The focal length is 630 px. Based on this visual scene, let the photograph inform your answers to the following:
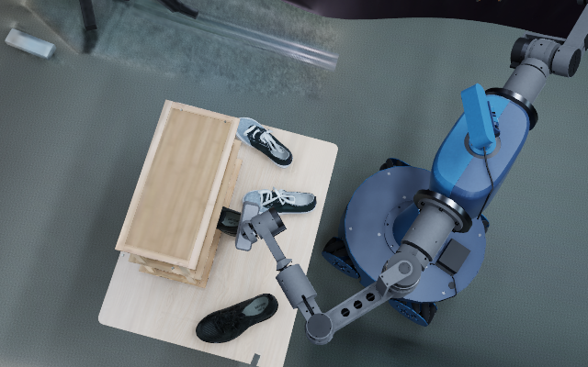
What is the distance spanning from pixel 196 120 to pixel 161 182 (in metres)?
0.211

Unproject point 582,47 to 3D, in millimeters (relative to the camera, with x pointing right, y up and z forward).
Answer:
(803, 380, 1748)

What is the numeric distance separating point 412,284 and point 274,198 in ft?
2.280

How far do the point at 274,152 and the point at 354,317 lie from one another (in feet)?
2.534

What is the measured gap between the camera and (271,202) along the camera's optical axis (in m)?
2.112

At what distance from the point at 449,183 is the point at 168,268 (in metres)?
0.875

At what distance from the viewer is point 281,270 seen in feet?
5.295

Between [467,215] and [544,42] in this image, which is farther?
[544,42]

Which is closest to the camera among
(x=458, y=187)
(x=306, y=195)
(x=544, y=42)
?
(x=458, y=187)

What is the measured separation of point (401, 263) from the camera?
1.528 m

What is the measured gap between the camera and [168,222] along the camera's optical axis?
1753 mm

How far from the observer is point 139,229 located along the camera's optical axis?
1.743 meters

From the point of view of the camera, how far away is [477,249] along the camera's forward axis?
2.477 m

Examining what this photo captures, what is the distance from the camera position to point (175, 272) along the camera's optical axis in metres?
1.896

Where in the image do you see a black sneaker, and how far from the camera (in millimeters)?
(232, 323), 1964 millimeters

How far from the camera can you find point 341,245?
99.90 inches

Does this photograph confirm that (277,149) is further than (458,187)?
Yes

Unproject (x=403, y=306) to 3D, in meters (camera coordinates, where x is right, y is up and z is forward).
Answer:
(0.438, -0.493, 2.499)
